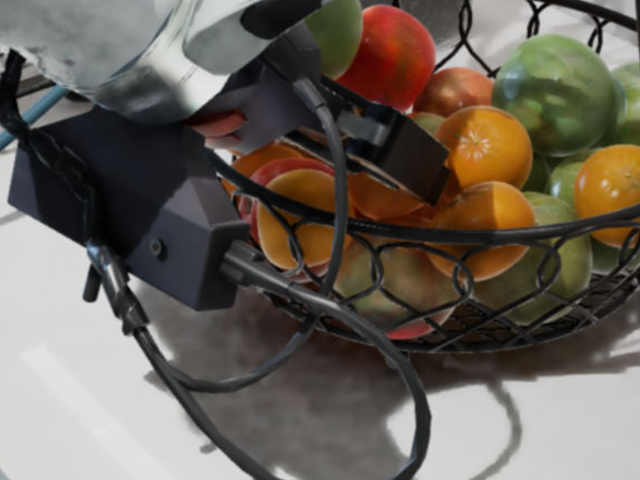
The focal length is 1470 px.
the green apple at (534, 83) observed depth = 803 mm.
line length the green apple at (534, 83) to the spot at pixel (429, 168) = 147 mm.
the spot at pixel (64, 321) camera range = 820 mm.
